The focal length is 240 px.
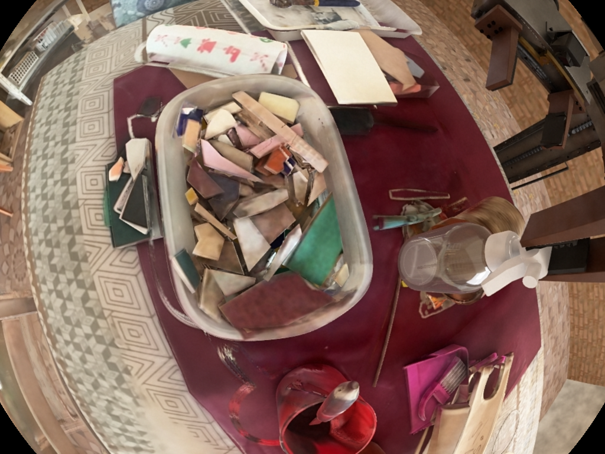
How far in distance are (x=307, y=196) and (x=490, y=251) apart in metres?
0.199

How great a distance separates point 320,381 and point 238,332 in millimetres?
97

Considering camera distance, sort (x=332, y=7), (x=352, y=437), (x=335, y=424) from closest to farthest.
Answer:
(x=352, y=437) < (x=335, y=424) < (x=332, y=7)

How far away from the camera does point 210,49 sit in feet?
0.818

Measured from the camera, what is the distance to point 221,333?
0.198 meters

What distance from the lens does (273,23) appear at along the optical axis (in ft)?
1.117

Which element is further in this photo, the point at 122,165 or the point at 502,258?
the point at 122,165

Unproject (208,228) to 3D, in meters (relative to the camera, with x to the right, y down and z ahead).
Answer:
(-0.094, 0.001, 0.230)

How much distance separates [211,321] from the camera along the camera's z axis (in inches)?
7.91

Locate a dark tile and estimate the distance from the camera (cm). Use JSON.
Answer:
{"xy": [137, 214], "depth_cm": 24.0}

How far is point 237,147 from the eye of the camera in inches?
10.75

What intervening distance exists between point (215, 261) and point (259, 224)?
2.33 inches

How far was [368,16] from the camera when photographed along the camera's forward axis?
0.391 meters

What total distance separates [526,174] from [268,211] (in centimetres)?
79.9

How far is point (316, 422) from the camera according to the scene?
198 mm

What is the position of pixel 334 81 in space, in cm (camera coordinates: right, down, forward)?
(4.3, -19.4, 28.0)

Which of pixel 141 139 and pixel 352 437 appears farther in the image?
pixel 141 139

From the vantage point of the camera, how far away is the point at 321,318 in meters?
0.216
